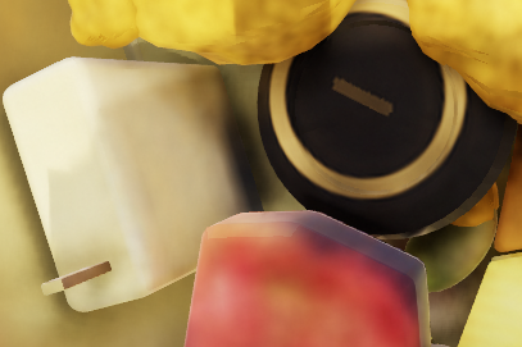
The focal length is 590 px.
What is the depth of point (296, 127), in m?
0.149
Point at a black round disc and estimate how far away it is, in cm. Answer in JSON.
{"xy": [352, 136], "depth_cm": 14.4}
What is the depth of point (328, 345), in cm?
11.6
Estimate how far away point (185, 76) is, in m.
0.164
